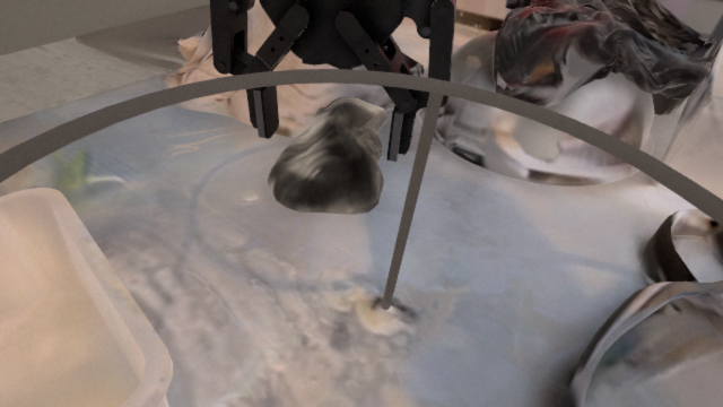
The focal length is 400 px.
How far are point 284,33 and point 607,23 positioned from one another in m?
0.265

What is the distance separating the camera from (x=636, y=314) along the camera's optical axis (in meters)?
0.187

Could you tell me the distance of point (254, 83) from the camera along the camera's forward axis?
0.124m

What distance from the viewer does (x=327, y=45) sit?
23.3 centimetres

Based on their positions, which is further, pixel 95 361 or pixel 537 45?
pixel 537 45

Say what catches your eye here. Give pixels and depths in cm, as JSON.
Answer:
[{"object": "wire ring stand", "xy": [20, 158], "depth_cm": 8.6}]

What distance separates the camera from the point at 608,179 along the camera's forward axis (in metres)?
0.318

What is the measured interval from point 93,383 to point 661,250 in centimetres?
29.5

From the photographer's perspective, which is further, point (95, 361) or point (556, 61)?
point (556, 61)

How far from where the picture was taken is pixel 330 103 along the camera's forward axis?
334mm

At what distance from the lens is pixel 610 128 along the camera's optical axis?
12.13 inches

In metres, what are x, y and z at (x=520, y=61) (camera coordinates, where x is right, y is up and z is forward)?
(0.119, 0.107, 0.303)

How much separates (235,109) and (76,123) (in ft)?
0.888

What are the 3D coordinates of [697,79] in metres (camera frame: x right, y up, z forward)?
(0.258, 0.095, 0.309)

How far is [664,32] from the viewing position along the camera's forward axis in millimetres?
426

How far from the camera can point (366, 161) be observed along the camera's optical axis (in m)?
0.284

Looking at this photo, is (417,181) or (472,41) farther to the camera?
(472,41)
